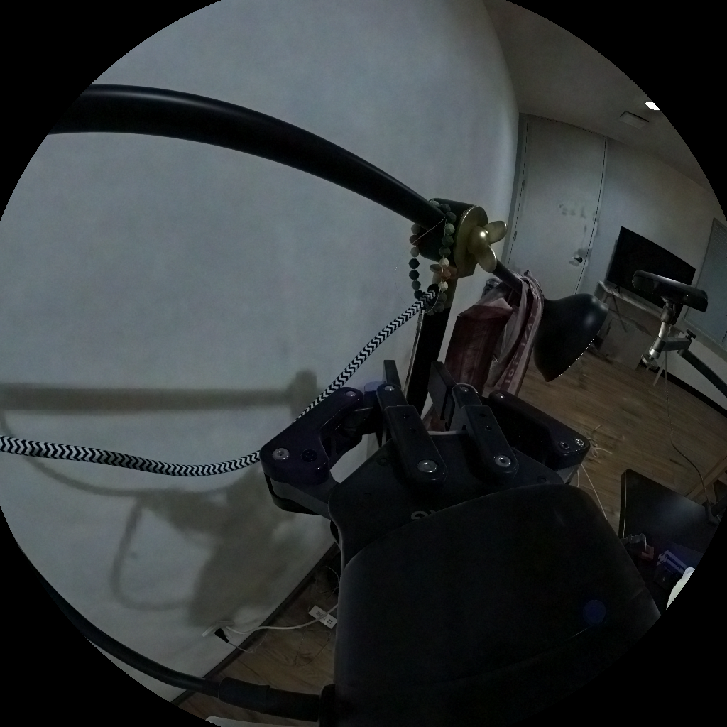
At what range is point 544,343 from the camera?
0.409m

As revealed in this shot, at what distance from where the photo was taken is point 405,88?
30.7cm

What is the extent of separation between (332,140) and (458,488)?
1.252 feet

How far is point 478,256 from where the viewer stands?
0.150 m

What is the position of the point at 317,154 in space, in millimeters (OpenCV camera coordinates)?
(-16, -72, 72)

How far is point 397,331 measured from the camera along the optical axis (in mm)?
674

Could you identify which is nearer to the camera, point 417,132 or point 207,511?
point 207,511

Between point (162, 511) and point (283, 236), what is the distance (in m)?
0.369

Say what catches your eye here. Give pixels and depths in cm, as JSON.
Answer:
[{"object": "black floor lamp", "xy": [472, 241], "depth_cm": 14.4}, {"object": "red striped cloth", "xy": [476, 326], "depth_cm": 37.7}]

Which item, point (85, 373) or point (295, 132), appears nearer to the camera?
point (295, 132)

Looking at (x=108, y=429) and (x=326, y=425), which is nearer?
(x=326, y=425)

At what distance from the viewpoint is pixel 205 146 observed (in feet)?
0.494

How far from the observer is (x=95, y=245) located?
0.373ft

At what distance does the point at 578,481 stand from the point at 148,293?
1.935 metres

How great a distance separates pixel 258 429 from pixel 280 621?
1018 mm

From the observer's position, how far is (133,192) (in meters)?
0.121

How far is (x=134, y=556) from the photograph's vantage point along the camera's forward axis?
0.634 feet

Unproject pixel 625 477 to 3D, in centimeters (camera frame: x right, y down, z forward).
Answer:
(56.2, 24.4, 34.1)
